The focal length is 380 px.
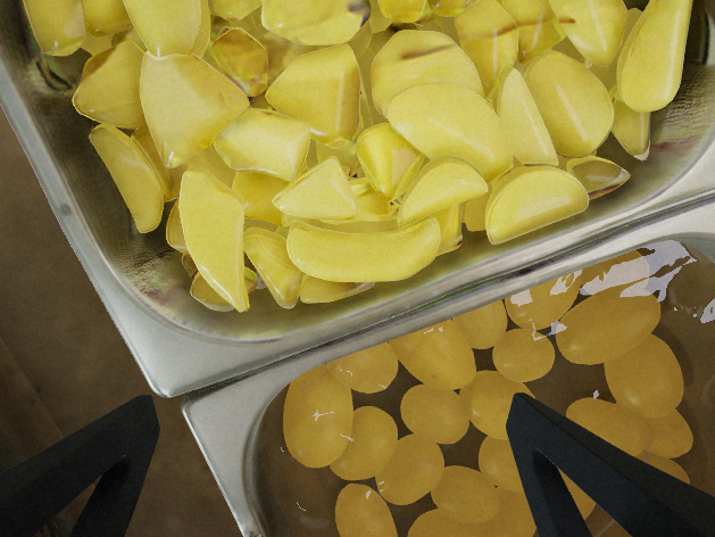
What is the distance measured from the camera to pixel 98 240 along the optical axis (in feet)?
0.57

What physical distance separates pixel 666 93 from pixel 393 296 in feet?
0.52

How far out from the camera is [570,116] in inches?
7.33

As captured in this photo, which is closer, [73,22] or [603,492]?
[603,492]

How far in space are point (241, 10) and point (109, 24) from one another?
0.06 meters

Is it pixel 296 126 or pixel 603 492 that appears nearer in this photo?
pixel 603 492

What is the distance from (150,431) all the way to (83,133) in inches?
6.39

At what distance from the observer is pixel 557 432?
0.284ft

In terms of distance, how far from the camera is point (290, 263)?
0.649 feet

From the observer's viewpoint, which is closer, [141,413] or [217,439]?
[141,413]

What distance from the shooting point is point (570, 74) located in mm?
185

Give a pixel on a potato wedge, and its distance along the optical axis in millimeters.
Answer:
[355, 249], 180 millimeters

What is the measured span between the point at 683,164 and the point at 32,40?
1.021 feet

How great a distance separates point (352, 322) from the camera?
18.4 cm

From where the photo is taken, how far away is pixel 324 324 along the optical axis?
0.18 m

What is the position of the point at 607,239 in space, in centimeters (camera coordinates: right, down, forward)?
(12.3, -1.4, 18.8)

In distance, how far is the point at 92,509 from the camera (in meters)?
0.09

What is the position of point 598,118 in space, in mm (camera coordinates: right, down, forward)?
(120, -74, 190)
